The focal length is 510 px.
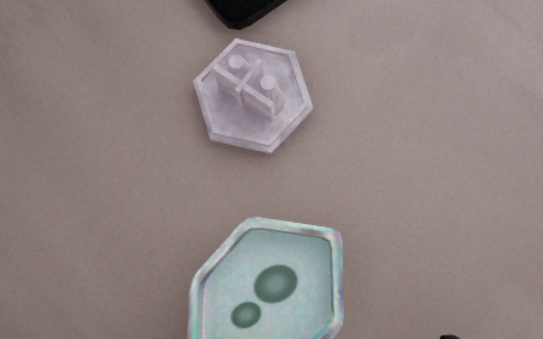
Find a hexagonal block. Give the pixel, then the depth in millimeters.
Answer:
[285, 278], 138 millimeters

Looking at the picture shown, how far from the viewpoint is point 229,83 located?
0.562ft

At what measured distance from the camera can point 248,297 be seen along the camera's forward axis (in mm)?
138

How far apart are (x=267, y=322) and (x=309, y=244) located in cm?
2.3

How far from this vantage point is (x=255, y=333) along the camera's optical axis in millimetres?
136

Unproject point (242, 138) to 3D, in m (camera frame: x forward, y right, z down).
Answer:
(0.184, -0.010, -0.011)

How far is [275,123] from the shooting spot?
187 mm

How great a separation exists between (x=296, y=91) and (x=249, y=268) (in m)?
0.076

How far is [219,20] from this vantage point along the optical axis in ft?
0.651

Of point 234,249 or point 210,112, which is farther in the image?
point 210,112

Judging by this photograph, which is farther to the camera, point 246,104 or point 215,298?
point 246,104

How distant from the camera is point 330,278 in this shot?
138 millimetres

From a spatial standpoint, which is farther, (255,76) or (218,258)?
(255,76)

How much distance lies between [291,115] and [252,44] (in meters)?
0.030

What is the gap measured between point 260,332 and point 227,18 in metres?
0.114

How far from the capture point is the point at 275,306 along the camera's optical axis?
0.137 m

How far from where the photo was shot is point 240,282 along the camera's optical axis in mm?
138

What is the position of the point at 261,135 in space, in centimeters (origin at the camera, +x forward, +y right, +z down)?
(18.7, -0.3, -1.2)
